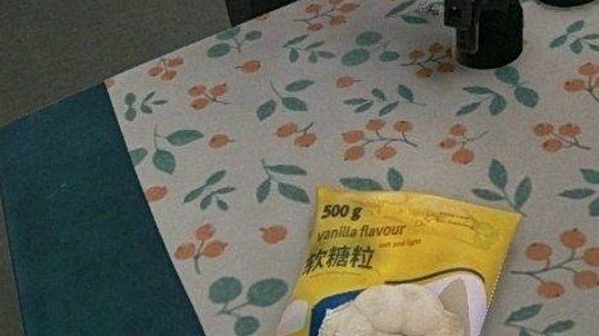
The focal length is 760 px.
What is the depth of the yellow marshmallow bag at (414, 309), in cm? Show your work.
True span: about 15.6 cm
Opposite edges: (298, 278), (481, 327)
Apparent span = sqrt((481 - 298)^2 + (327 - 278)^2) = 189 px
Depth = focal length * true span / apparent span = 760 * 15.6 / 189 = 62.7 cm
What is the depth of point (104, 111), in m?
0.977
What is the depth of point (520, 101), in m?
0.802
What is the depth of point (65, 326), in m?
0.750
